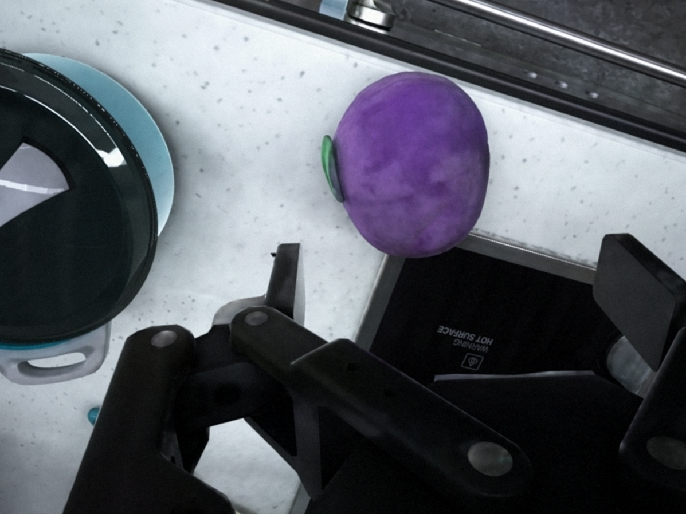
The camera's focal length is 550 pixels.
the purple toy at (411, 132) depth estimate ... 214 mm
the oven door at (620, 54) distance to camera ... 537 mm
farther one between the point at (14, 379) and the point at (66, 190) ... The point at (14, 379)
